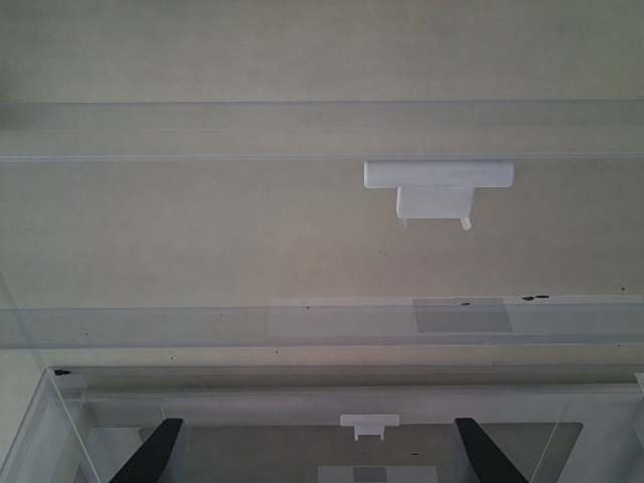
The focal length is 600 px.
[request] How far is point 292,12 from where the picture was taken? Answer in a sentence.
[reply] Measured from the camera, point 292,12 is 20.4 cm away.
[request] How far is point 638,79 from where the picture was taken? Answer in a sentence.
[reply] Measured from the camera, point 638,79 is 22.1 cm away.
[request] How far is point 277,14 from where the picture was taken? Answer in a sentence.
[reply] Measured from the camera, point 277,14 is 20.4 cm away.
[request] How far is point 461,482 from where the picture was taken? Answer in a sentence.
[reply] Measured from the camera, point 461,482 is 12.5 cm away.
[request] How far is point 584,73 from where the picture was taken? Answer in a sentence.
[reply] Measured from the camera, point 584,73 is 21.9 cm away.
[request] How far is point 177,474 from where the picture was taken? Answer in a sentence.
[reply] Measured from the camera, point 177,474 is 12.5 cm away.
